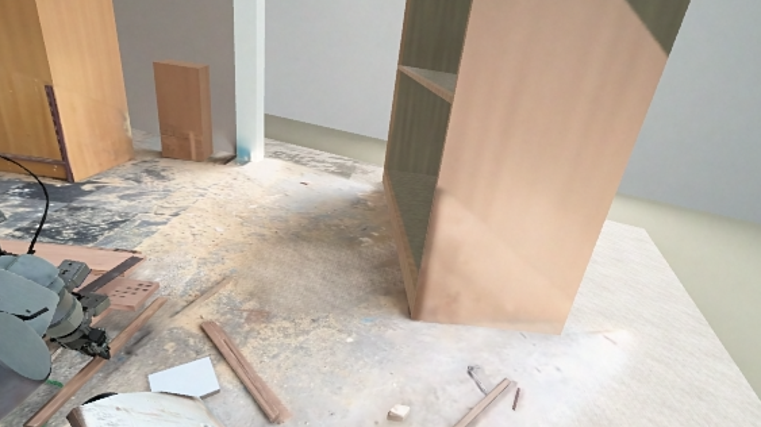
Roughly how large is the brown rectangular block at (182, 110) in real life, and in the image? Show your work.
Real size ≈ 56.0 cm
Edges: (180, 61), (185, 159)
Size in the image = sqrt((185 - 180)^2 + (159 - 61)^2) = 98 px
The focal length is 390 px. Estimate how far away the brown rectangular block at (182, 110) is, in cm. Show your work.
Depth = focal length * real size / size in the image = 390 * 56.0 / 98 = 222.9 cm
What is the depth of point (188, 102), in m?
2.228
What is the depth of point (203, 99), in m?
2.280
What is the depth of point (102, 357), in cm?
82.5
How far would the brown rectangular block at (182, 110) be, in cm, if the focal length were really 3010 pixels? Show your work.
Depth = focal length * real size / size in the image = 3010 * 56.0 / 98 = 1720.0 cm
